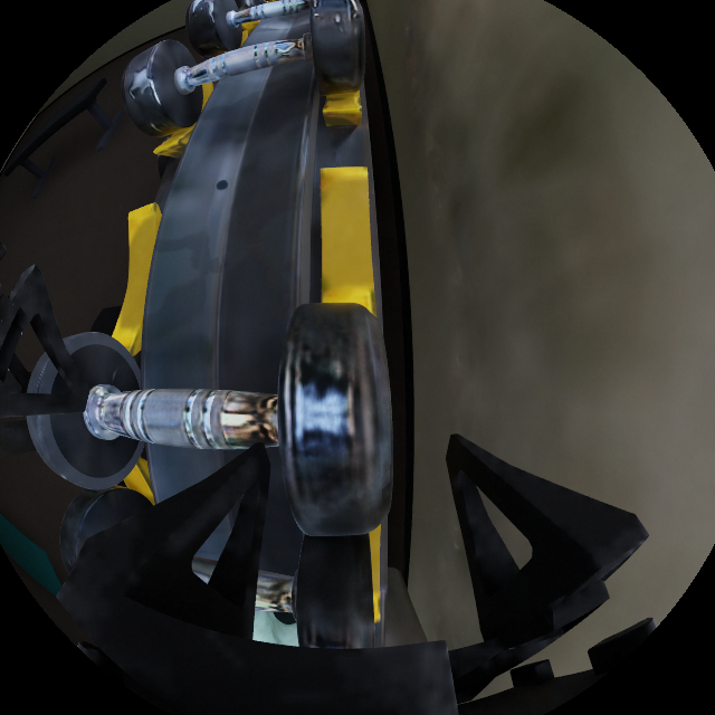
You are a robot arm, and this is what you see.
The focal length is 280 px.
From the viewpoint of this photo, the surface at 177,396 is 12.2 cm away.
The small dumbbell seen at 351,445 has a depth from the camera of 7.7 cm.
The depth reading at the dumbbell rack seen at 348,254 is 20.1 cm.
